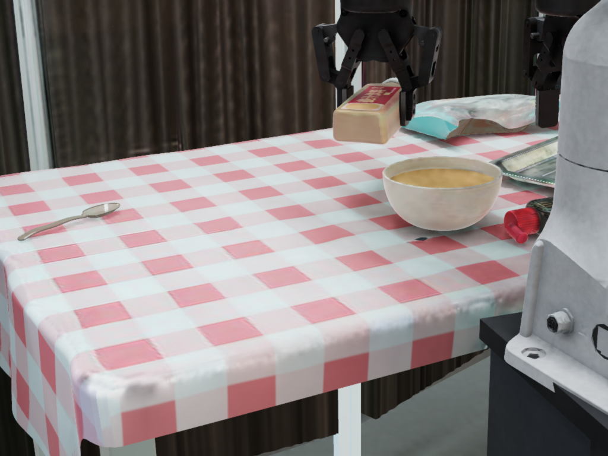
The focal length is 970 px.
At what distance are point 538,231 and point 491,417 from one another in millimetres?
235

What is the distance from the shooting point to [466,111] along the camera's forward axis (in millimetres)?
1297

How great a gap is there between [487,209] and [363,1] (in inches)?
9.61

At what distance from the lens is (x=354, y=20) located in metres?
1.019

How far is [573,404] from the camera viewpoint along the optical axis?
61.3cm

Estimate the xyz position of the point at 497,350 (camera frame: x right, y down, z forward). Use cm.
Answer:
(14.1, 8.9, 70.9)

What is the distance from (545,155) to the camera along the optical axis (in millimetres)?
1189

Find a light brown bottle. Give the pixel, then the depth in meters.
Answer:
(376, 104), 1.011 meters

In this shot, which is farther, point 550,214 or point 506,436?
point 506,436

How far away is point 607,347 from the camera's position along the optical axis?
0.619 m

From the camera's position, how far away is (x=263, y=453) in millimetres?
1702

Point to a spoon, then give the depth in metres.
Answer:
[103,209], 1.049 metres

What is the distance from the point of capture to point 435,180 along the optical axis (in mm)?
979

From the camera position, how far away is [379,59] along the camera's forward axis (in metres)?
1.025

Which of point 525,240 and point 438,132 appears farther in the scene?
point 438,132

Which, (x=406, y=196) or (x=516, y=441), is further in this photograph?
(x=406, y=196)

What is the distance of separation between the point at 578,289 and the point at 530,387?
0.100 metres

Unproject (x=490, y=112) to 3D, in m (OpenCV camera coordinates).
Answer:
(0.249, -0.154, 1.302)

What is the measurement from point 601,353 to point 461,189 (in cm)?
31.3
